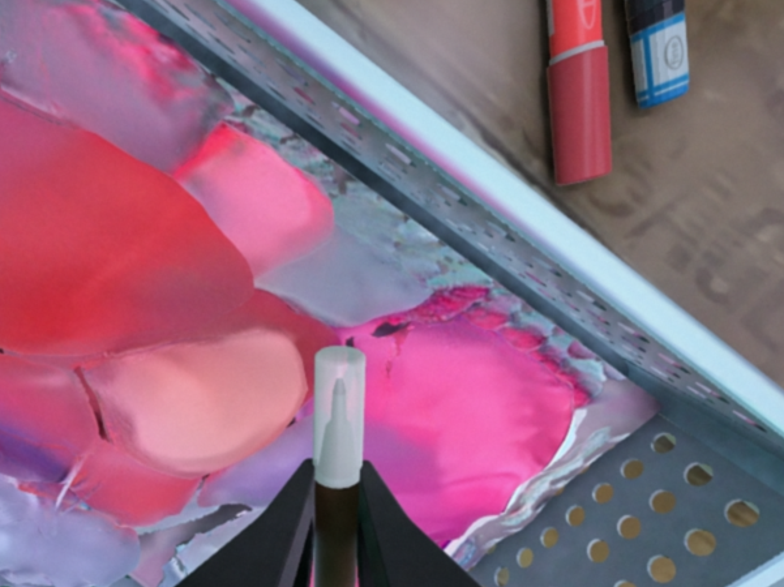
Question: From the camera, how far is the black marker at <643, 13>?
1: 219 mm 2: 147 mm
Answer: 2

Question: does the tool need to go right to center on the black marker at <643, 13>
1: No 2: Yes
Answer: 2

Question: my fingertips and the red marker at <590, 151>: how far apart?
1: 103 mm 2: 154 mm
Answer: 2

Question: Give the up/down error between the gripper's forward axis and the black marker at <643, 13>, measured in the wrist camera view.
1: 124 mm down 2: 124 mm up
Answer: 2

